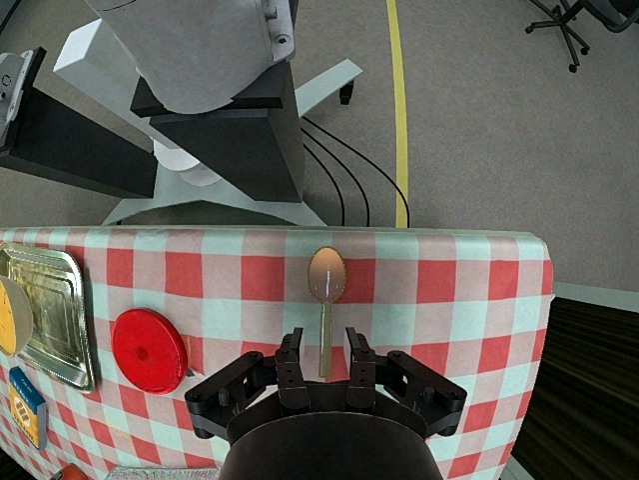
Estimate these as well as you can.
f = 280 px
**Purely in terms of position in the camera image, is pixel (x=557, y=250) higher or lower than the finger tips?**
higher

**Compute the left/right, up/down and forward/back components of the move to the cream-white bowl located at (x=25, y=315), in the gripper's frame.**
left by 39.2 centimeters, down by 2.6 centimeters, forward by 1.5 centimeters

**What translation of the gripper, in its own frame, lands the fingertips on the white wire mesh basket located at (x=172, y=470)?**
left by 19.2 centimeters, down by 22.2 centimeters, forward by 2.1 centimeters

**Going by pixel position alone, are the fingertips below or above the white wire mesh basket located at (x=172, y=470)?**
above

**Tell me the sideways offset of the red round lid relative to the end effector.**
left by 17.7 centimeters

